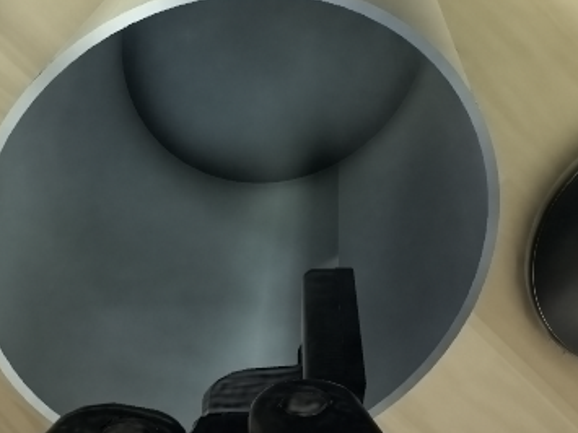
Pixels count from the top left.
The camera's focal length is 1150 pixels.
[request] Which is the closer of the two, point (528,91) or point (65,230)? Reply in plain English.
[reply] Between point (528,91) and point (65,230), the one more in the foreground is point (65,230).
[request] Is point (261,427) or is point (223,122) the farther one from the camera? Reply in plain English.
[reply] In terms of distance to the camera, between point (261,427) and point (223,122) the larger belongs to point (223,122).
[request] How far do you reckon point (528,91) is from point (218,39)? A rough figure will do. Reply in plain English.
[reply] The segment joining point (528,91) and point (218,39) has a length of 4 inches.
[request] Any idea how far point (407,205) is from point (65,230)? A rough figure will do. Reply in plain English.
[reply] The real-world distance between point (407,205) and point (65,230) is approximately 3 inches.
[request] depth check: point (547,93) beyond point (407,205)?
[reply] yes
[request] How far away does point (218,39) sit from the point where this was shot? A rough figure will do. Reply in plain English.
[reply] The distance from the camera to point (218,39) is 13 inches.
